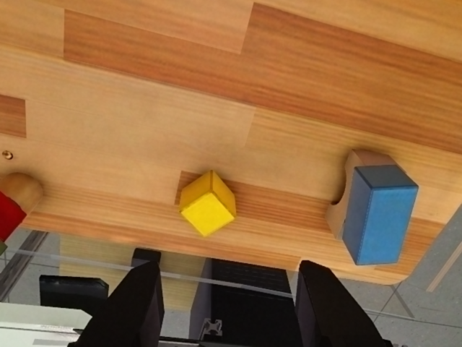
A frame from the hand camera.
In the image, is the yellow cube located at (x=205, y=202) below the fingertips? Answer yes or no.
No.

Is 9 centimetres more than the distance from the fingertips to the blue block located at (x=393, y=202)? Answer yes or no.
No.

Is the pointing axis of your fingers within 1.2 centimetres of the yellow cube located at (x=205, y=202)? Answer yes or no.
No.

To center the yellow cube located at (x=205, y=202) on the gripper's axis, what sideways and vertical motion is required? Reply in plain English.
It's 1.7 centimetres left and 1.5 centimetres down in the gripper's frame.

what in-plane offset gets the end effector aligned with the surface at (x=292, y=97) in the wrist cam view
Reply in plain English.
Jog 4.2 centimetres right and 5.0 centimetres up.

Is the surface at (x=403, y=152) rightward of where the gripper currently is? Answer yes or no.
Yes.

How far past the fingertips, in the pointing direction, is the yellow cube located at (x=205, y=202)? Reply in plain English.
9.4 centimetres forward.

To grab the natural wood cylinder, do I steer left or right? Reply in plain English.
Left.

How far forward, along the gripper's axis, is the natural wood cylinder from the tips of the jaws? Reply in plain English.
10.2 centimetres forward.

